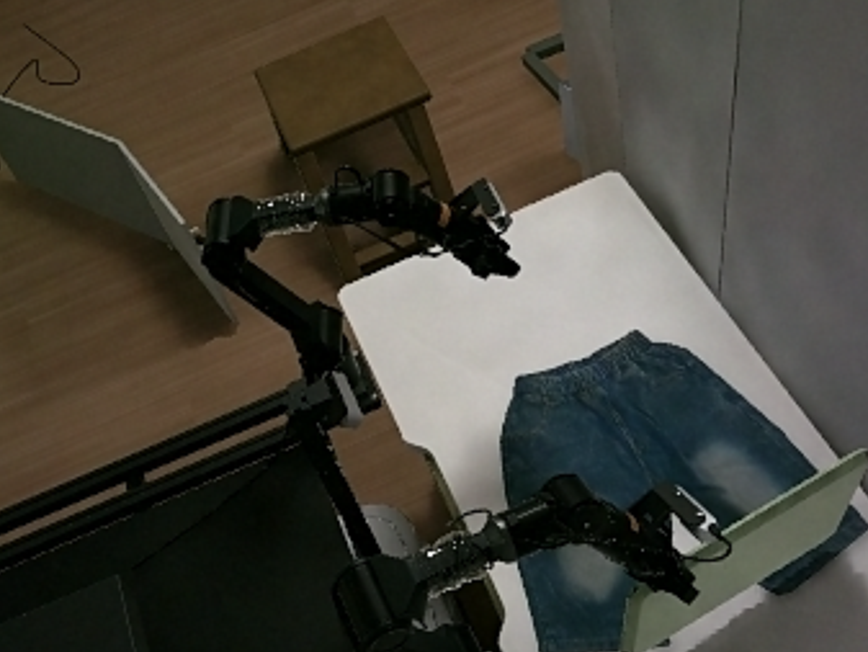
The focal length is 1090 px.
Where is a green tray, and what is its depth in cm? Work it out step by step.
Pixel: (792, 529)
Edge pixels: (623, 629), (860, 482)
Apparent size = sqrt((860 - 623)**2 + (629 - 482)**2) = 279 px
True size ~ 36.9 cm
Depth = focal length * true size / apparent size = 1090 * 36.9 / 279 = 144.2 cm
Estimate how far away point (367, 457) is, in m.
2.731
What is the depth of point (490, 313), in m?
2.011
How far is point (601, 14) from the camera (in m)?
1.973
